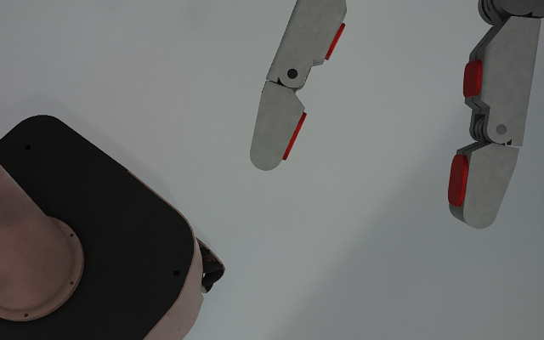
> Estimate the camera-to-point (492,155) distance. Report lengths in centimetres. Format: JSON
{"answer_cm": 34.9}
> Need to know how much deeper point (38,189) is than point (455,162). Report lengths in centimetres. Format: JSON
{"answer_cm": 77.8}
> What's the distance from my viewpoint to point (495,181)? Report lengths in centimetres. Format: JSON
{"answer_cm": 35.0}
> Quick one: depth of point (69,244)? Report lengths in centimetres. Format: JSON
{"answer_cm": 108.2}
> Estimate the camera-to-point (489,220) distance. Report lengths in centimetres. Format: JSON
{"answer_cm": 35.2}
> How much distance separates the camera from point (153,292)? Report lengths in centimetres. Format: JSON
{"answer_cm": 105.6}
